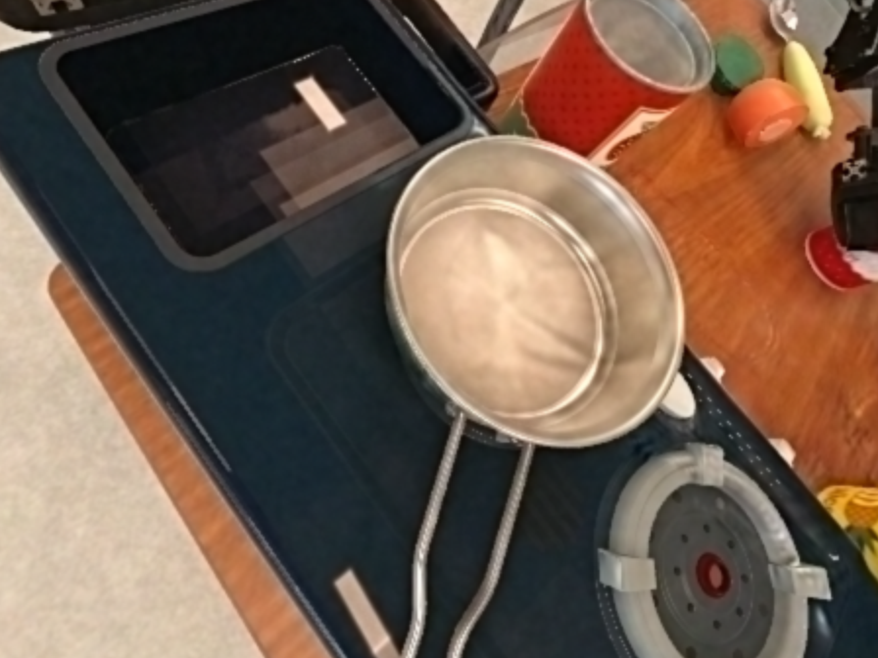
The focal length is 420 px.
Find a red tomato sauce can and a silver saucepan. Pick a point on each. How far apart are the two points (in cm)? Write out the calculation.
Red tomato sauce can: at (628, 30), depth ≈ 18.4 cm
Silver saucepan: at (475, 306), depth ≈ 14.7 cm
Gap in the image plane ≈ 14.1 cm
Depth gap = 18.4 − 14.7 = 3.7 cm
Distance = √(gap in the image plane² + depth gap²) = √(14.1² + 3.7²) = 14.6 cm
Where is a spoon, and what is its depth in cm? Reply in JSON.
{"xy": [784, 22], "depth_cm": 37.1}
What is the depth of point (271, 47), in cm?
20.1
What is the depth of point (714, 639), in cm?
14.1
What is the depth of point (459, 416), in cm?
10.5
